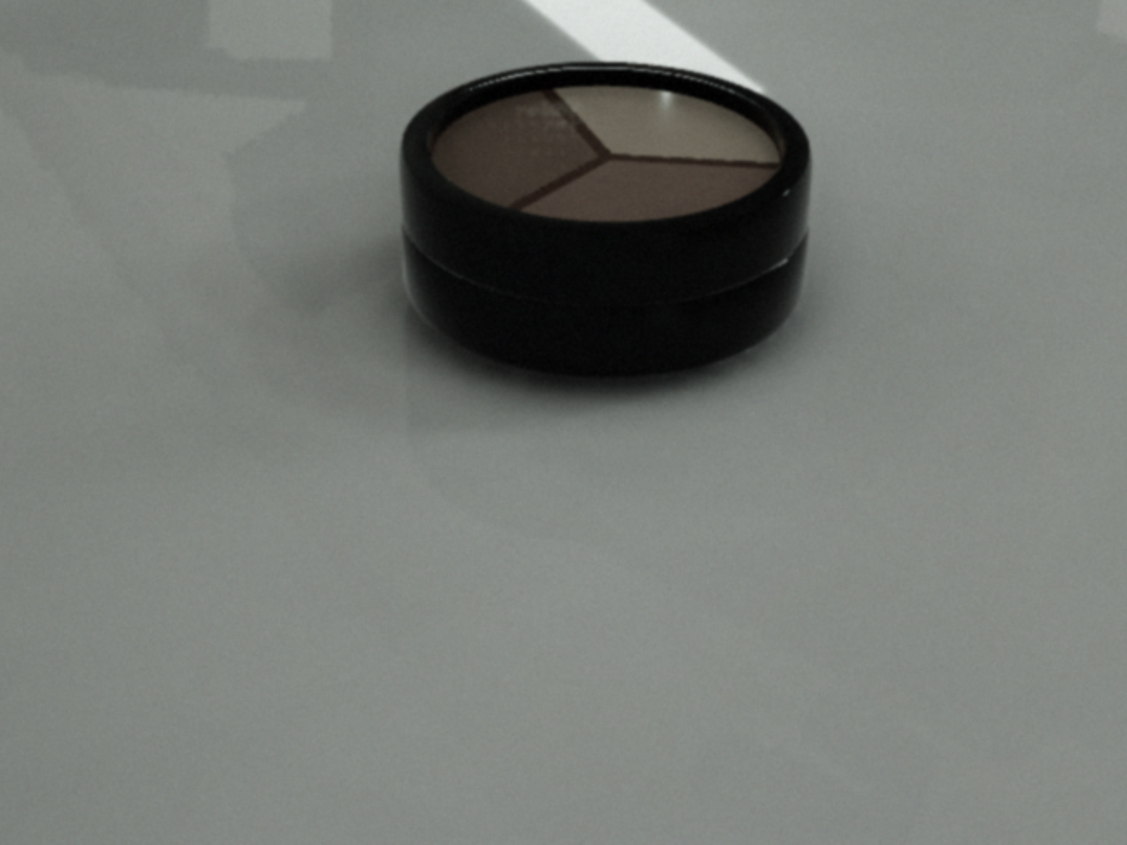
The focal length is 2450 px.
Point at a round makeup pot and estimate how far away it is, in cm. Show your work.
Position in the image: (638, 158)
Edge pixels: (401, 219), (808, 219)
Size in the image = 808 - 401 = 407 px
True size ~ 4.8 cm
Depth = focal length * true size / size in the image = 2450 * 4.8 / 407 = 28.9 cm
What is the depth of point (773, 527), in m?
0.262
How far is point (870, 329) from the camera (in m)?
0.301
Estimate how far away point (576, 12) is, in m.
0.385
